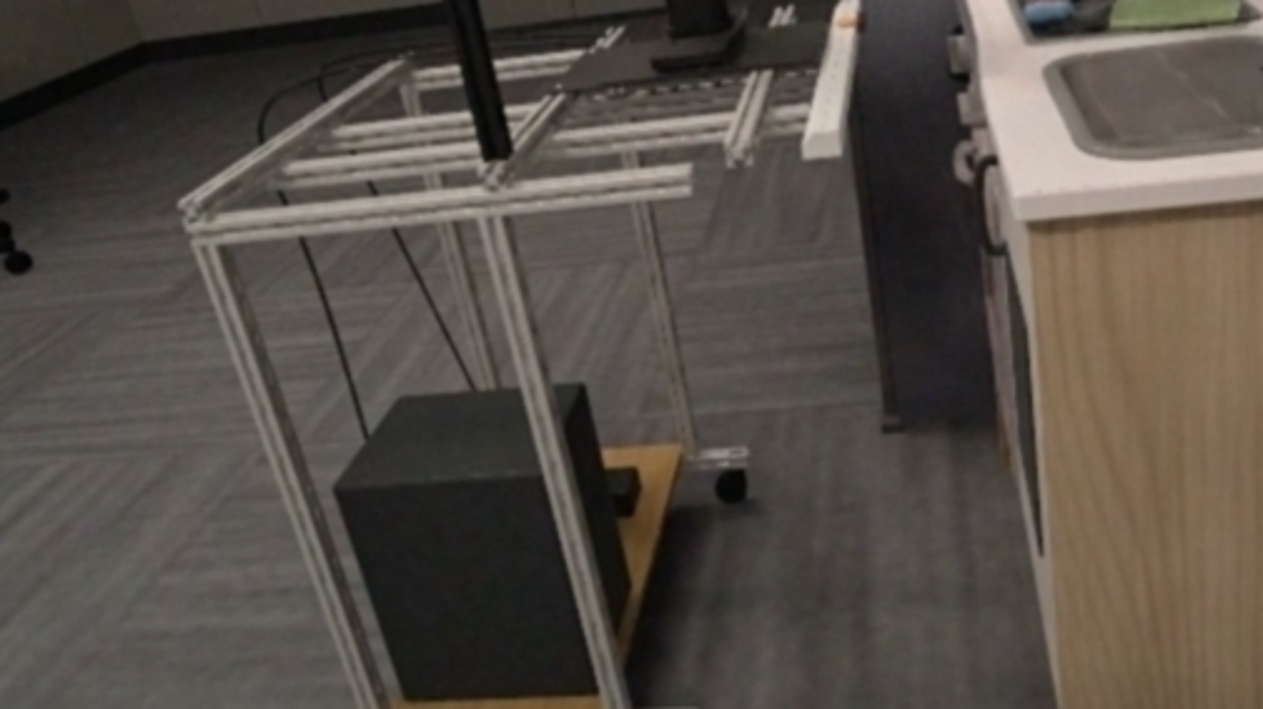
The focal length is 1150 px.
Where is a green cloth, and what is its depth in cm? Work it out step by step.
Pixel: (1196, 13)
Opposite edges: (1110, 12), (1240, 3)
Apparent size = sqrt((1240 - 1110)^2 + (12 - 3)^2) = 130 px
Physical size: about 10.5 cm
Depth = focal length * physical size / apparent size = 1150 * 10.5 / 130 = 92.9 cm
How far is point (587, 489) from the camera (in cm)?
114.2
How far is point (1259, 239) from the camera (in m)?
0.705
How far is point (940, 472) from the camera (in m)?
1.522
